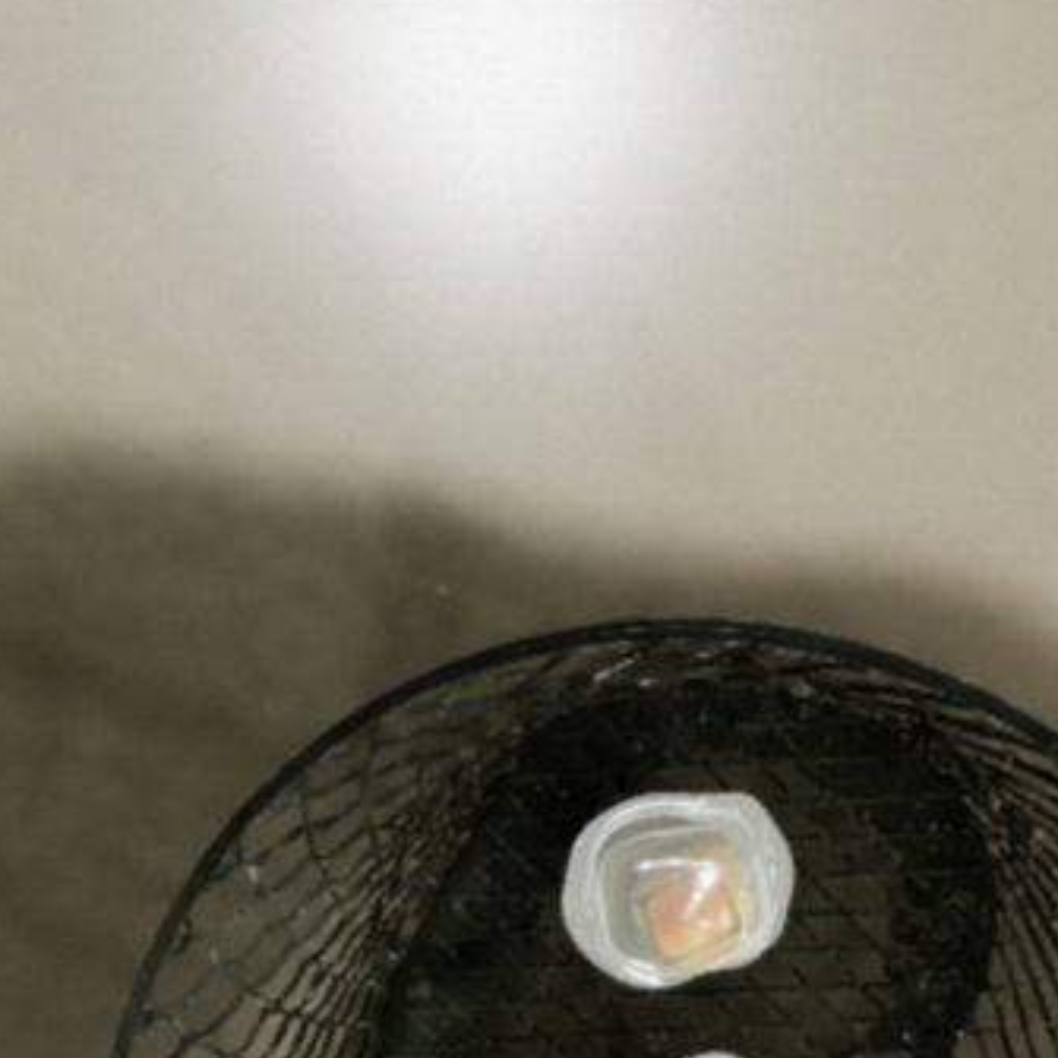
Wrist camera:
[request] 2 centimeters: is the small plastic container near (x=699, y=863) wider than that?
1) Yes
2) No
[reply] 1) Yes
